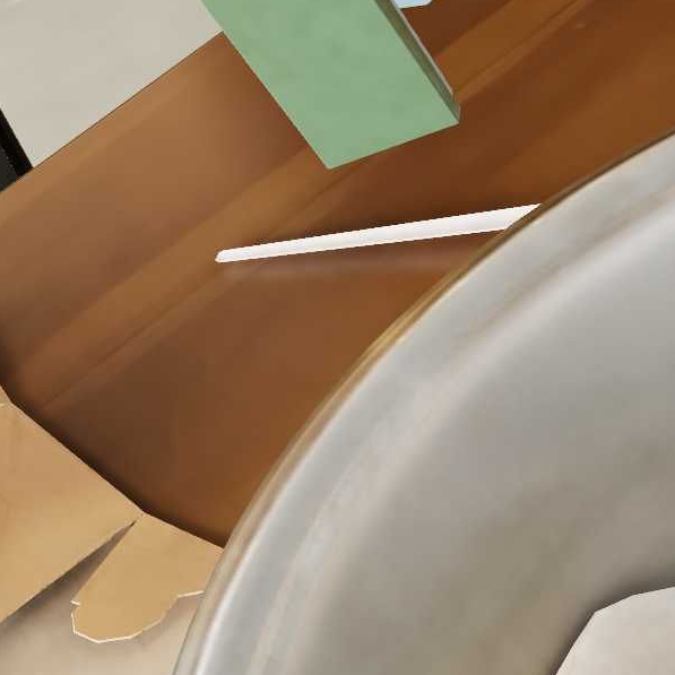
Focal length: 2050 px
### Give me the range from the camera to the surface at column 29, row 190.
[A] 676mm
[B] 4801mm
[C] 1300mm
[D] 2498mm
A

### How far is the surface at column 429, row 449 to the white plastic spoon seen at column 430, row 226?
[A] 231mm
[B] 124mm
A

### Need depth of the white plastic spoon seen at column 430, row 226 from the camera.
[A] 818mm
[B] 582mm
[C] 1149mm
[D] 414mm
B

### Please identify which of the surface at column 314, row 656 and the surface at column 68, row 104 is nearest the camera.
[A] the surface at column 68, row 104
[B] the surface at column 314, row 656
B

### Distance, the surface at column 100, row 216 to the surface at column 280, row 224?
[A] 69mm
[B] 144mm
A

